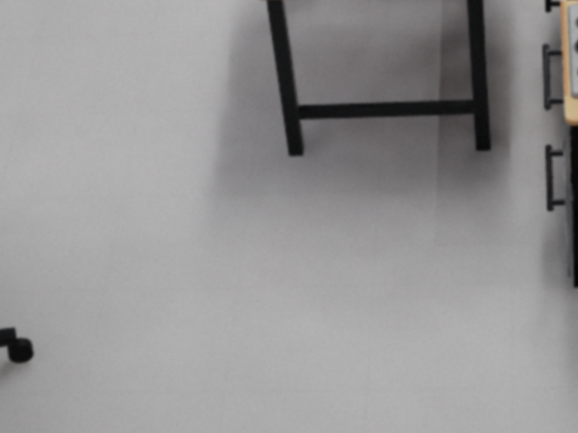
Prompt: How far away from the viewer does the oven door at column 568, row 198 sit?
Response: Looking through the camera, the oven door at column 568, row 198 is about 4.29 meters away.

Prompt: How much deeper does the surface at column 65, row 59 sit in the image than the surface at column 101, row 365?
Response: The surface at column 65, row 59 sits deeper in the scene than the surface at column 101, row 365, by 0.77 meters.

Prompt: Depth estimate for the surface at column 275, row 172, please.
Response: From the viewpoint of this photo, the surface at column 275, row 172 is 4.83 meters away.

Prompt: What's the camera depth reading for the surface at column 210, row 64?
Response: Measured from the camera, the surface at column 210, row 64 is 5.15 meters away.

Prompt: What distance is there between the surface at column 101, row 365 and the oven door at column 568, row 198?
Response: In the real scene, the surface at column 101, row 365 and the oven door at column 568, row 198 are separated by 1.07 meters, point to point.

Prompt: More than 9.8 meters between the camera and the surface at column 182, row 127? Reply YES or NO.
Response: NO

